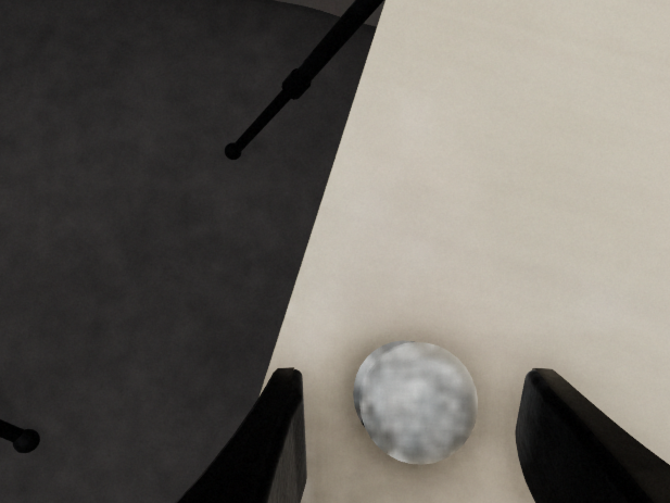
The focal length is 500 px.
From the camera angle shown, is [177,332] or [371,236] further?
[177,332]

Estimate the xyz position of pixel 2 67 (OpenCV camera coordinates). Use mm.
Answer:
(-632, -349, 985)

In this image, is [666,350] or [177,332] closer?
[666,350]

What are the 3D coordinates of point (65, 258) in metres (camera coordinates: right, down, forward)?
(-0.477, 0.012, 0.908)

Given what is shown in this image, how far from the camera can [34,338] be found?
0.881m

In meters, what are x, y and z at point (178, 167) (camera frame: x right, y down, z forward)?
(-0.287, -0.153, 0.938)

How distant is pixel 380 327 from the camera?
14.1cm

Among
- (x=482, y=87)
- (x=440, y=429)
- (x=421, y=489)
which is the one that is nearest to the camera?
(x=440, y=429)

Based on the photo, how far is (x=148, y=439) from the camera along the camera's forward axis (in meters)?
0.843

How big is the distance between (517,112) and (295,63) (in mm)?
892

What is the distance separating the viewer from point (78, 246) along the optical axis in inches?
35.91

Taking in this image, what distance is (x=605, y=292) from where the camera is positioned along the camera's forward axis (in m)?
0.142

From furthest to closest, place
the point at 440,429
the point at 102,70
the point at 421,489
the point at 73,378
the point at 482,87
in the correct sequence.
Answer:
the point at 102,70 → the point at 73,378 → the point at 482,87 → the point at 421,489 → the point at 440,429

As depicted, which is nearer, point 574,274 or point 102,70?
point 574,274

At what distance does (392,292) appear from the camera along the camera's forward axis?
0.143 metres

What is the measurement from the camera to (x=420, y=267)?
144mm

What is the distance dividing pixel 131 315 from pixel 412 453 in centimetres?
86.7

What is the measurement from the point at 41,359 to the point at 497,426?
0.928m

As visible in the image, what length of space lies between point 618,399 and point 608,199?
0.057 m

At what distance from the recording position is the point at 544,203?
147 mm

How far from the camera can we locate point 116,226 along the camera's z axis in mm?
918

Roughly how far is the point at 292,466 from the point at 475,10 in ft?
0.473
